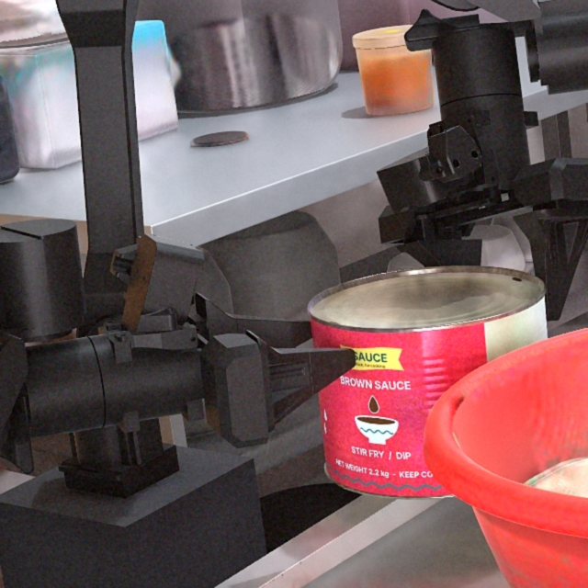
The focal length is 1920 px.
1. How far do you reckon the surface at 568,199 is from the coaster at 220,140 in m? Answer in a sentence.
It's about 1.24 meters.
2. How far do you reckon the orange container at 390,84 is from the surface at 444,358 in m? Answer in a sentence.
It's about 1.34 meters.
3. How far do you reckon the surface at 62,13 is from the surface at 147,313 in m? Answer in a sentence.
It's about 0.25 meters.
